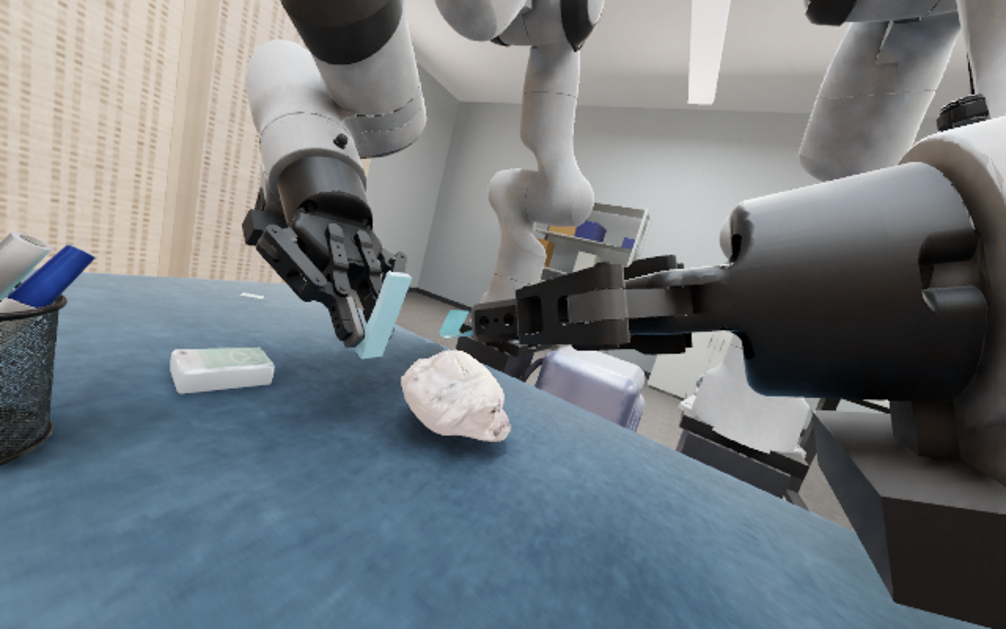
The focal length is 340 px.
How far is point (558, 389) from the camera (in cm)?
72.9
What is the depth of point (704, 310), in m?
0.109
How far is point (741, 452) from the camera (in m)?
0.535
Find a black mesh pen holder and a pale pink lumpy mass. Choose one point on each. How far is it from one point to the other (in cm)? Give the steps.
Black mesh pen holder: at (16, 448), depth ≈ 20.6 cm
Pale pink lumpy mass: at (466, 406), depth ≈ 31.5 cm
Offset across the image ≈ 26.3 cm
Depth offset = 31.5 - 20.6 = 10.9 cm
Total distance = sqrt(offset across the image^2 + depth offset^2) = sqrt(26.3^2 + 10.9^2) = 28.5 cm
